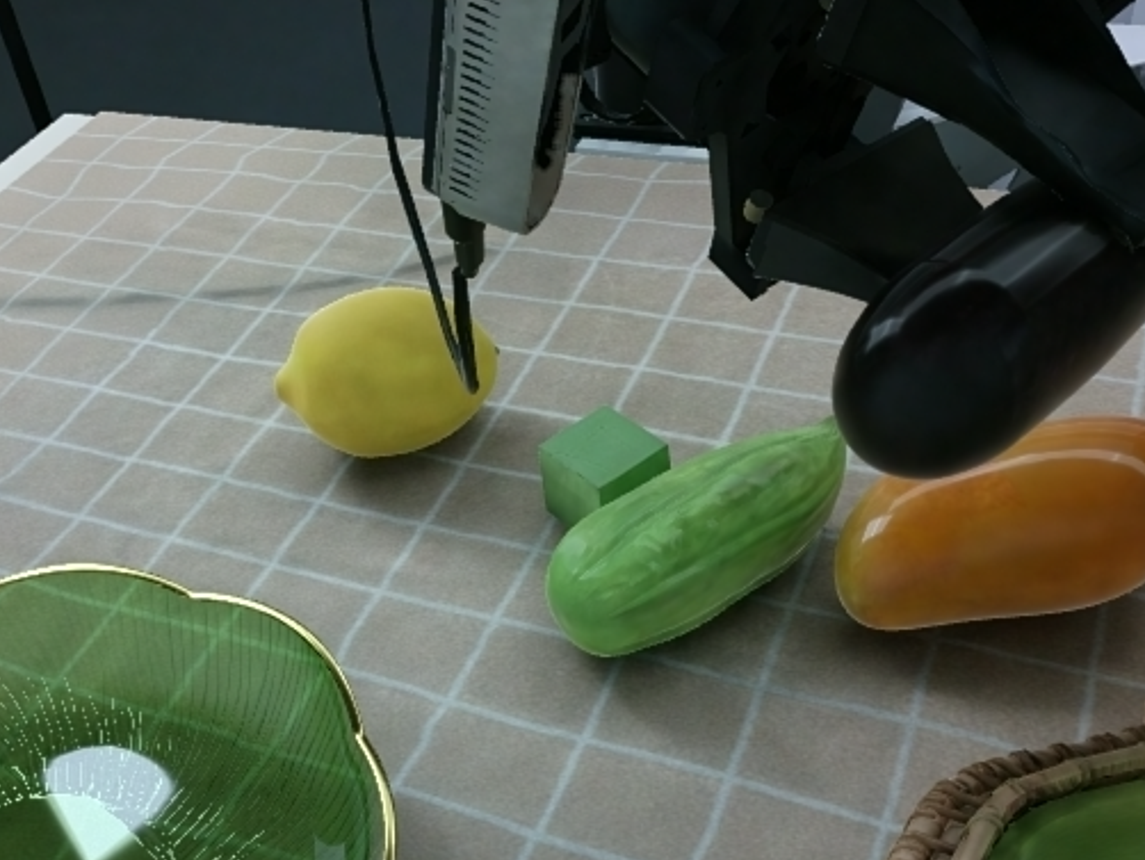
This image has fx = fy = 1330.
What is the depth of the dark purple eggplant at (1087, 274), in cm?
26.3
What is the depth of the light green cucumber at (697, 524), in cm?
45.2
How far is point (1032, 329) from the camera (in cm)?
24.3
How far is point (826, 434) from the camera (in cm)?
46.6
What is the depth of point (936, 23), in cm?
25.2
